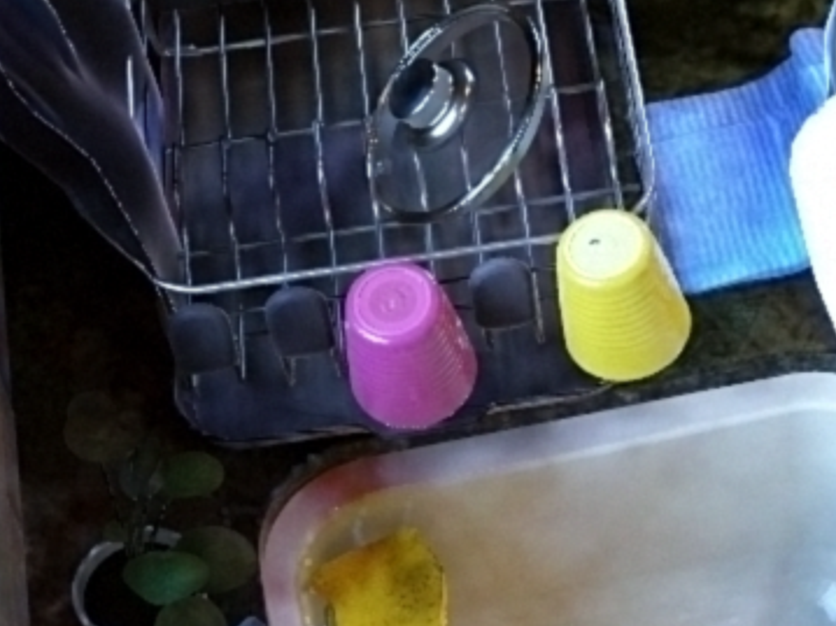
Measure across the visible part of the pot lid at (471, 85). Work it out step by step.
Real span: about 15.3 cm
Edges: (402, 223), (512, 4)
Apparent span = sqrt((512 - 402)^2 + (223 - 4)^2) = 245 px
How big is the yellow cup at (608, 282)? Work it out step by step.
Real span: about 10.4 cm
Edges: (580, 216), (647, 374)
Apparent span = sqrt((647 - 580)^2 + (374 - 216)^2) = 172 px
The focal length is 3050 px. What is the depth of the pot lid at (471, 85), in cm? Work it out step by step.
Depth = focal length * real span / apparent span = 3050 * 15.3 / 245 = 190.5 cm
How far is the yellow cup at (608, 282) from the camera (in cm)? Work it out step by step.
Depth = focal length * real span / apparent span = 3050 * 10.4 / 172 = 184.4 cm
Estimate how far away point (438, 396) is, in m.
1.783
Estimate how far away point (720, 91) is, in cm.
201.7
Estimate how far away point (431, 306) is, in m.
1.748
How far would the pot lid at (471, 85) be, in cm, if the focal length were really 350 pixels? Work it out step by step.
Depth = focal length * real span / apparent span = 350 * 15.3 / 245 = 21.9 cm
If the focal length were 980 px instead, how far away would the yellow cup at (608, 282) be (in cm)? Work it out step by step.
Depth = focal length * real span / apparent span = 980 * 10.4 / 172 = 59.3 cm
